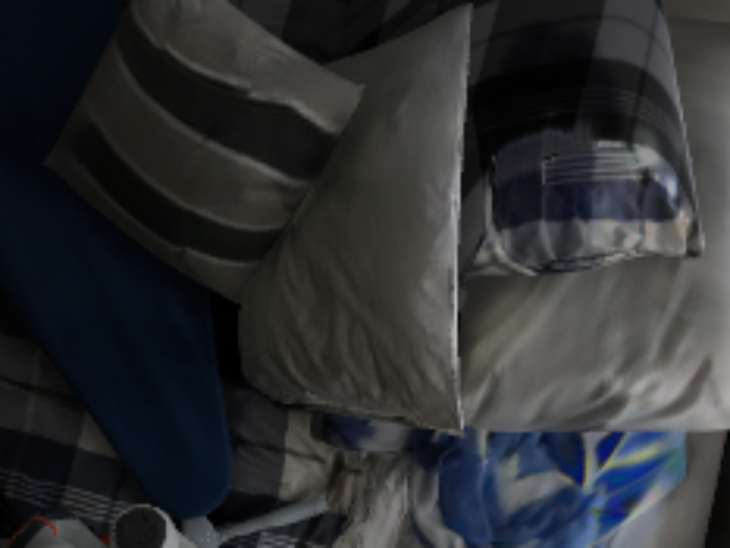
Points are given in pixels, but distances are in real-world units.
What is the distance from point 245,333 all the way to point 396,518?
1.175 ft

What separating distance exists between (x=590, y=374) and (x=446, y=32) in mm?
538

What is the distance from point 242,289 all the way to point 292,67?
0.37 m

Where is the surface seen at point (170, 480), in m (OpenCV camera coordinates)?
(-0.288, 0.307, 2.954)

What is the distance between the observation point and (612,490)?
2.96 m

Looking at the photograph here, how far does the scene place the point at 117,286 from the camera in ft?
9.89

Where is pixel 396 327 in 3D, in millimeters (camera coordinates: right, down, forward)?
(44, 74, 2762)

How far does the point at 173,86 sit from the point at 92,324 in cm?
41.4

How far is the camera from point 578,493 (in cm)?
294.0

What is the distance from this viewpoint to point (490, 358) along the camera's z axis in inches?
114.86

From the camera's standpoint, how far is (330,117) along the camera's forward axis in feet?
9.27

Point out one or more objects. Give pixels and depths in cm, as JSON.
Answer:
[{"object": "plain pillow", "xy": [377, 267], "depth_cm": 277.7}, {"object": "gray striped pillow", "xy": [202, 86], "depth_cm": 280.3}]

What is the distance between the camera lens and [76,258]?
3.02m

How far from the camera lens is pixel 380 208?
2.78 metres

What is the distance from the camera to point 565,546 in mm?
2942
